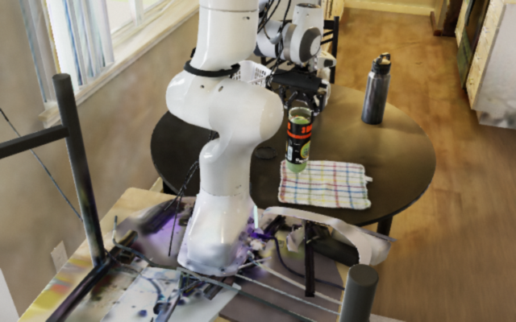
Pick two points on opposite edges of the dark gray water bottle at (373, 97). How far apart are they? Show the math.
Actual span ≈ 8.4 cm
Edge pixels: (364, 96), (386, 100)
Span in the image = √((386 − 364)² + (100 − 96)²) = 22 px
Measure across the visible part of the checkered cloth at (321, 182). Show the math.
Actual span ≈ 27.8 cm
Edge pixels: (281, 180), (365, 186)
Span in the image = √((365 − 281)² + (186 − 180)²) = 84 px
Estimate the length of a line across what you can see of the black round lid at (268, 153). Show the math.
Actual span ≈ 8.1 cm
Edge pixels: (254, 153), (277, 153)
Span in the image = 277 − 254 = 23 px
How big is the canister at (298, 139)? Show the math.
Actual span ≈ 22.2 cm
Edge pixels: (296, 175), (301, 107)
Span in the image = √((301 − 296)² + (175 − 107)²) = 68 px
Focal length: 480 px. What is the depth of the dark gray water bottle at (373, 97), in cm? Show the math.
Distance from the camera = focal length × actual span ÷ span in the image = 480 × 8.4 ÷ 22 = 183.3 cm
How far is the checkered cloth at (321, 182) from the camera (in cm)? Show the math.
Distance from the camera = focal length × actual span ÷ span in the image = 480 × 27.8 ÷ 84 = 158.9 cm
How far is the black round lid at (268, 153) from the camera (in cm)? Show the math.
Distance from the camera = focal length × actual span ÷ span in the image = 480 × 8.1 ÷ 23 = 169.0 cm
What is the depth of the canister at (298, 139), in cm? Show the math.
Distance from the camera = focal length × actual span ÷ span in the image = 480 × 22.2 ÷ 68 = 156.7 cm
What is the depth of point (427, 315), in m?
2.105
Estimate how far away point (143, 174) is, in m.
2.533
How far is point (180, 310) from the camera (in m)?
1.000
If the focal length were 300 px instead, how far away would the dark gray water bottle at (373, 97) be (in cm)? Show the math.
Distance from the camera = focal length × actual span ÷ span in the image = 300 × 8.4 ÷ 22 = 114.5 cm
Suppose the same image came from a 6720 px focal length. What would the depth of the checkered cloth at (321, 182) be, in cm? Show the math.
Distance from the camera = focal length × actual span ÷ span in the image = 6720 × 27.8 ÷ 84 = 2224.0 cm
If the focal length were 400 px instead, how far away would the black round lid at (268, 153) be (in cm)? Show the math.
Distance from the camera = focal length × actual span ÷ span in the image = 400 × 8.1 ÷ 23 = 140.9 cm
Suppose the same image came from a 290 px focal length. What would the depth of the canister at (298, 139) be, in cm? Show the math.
Distance from the camera = focal length × actual span ÷ span in the image = 290 × 22.2 ÷ 68 = 94.7 cm
